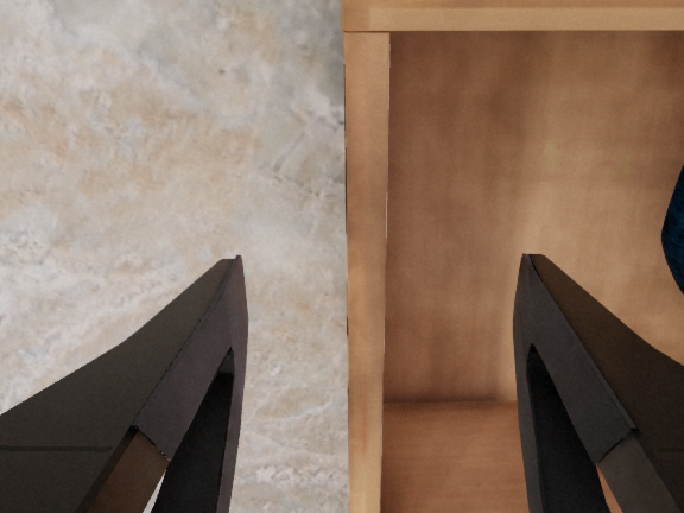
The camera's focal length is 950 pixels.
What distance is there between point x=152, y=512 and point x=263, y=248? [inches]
About 3.0in apart.

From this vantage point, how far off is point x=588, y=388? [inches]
About 3.9in.

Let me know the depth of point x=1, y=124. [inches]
I'd estimate 6.8in.

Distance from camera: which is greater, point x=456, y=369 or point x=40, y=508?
Point x=456, y=369 is further.

